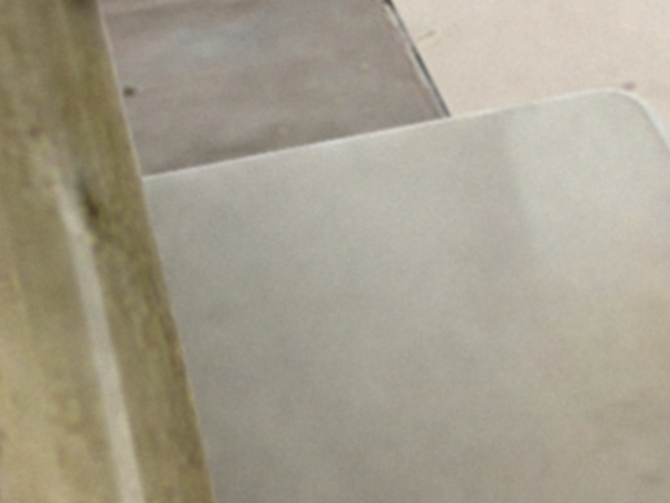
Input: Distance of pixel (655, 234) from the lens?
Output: ~0.782 m
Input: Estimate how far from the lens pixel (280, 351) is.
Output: ~0.755 m
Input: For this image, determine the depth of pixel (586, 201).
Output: ~0.792 m
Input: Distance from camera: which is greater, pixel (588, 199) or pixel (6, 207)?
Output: pixel (588, 199)
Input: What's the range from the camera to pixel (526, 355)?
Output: ~0.751 m
